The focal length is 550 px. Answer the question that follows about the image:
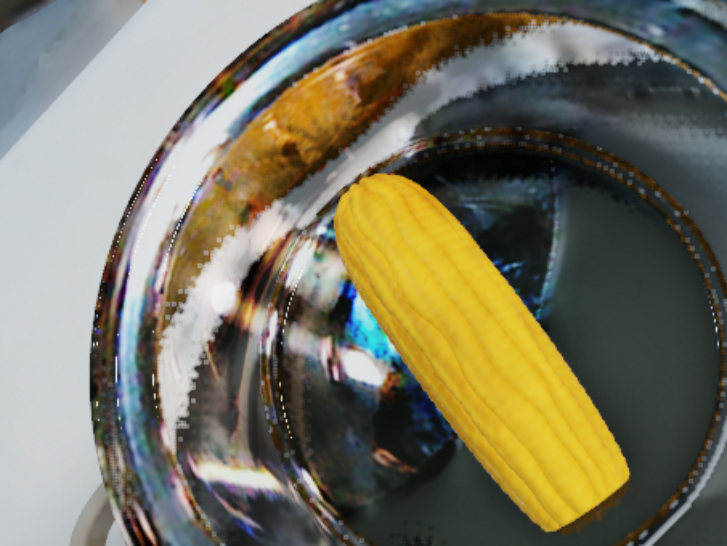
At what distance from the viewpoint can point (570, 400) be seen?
0.183 meters

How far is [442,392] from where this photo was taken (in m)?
0.200

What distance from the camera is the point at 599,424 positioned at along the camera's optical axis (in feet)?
0.606

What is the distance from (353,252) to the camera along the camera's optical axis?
0.750 ft

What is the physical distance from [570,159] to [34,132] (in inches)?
17.02

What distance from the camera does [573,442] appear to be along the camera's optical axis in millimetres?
176

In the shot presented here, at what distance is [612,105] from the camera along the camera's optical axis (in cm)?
20.6

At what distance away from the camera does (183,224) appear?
0.212 meters

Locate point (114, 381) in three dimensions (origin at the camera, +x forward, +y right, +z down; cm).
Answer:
(19.2, -8.5, 3.7)

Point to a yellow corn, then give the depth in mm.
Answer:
[454, 280], 202 mm

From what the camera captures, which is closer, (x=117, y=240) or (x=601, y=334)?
(x=117, y=240)

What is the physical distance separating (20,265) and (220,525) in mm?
340

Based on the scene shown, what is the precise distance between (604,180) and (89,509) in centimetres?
24.2

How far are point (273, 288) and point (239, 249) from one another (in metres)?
0.034

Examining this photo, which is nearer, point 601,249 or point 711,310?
point 711,310

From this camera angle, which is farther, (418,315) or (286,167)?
(286,167)

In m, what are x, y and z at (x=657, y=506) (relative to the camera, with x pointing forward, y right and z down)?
(0.197, 0.111, 0.089)

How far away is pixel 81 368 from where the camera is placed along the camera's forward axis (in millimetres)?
376
